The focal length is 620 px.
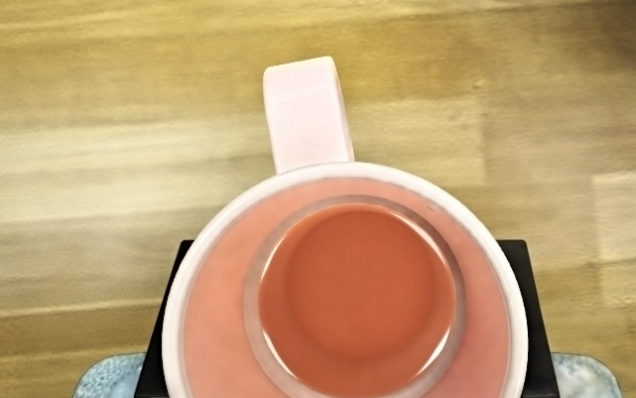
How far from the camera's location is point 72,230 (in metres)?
0.199

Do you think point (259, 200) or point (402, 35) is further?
point (402, 35)

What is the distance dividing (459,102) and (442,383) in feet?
0.288

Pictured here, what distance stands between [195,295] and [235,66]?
0.097 metres

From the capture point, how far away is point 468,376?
126mm

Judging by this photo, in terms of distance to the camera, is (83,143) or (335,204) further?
(83,143)

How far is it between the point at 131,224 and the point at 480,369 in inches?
4.70

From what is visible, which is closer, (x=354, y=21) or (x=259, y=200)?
(x=259, y=200)

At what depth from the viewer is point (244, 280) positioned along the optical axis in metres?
0.141

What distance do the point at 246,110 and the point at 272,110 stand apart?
0.283 feet

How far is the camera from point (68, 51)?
19.8 cm

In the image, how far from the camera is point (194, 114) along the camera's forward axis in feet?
0.637

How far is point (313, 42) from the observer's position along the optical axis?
0.190 meters

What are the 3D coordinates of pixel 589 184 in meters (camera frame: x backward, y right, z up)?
(-0.183, 0.083, 0.005)

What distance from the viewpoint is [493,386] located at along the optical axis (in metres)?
0.111

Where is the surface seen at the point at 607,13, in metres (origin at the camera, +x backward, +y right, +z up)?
(-0.181, 0.089, 0.057)

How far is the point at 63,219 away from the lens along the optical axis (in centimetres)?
19.9
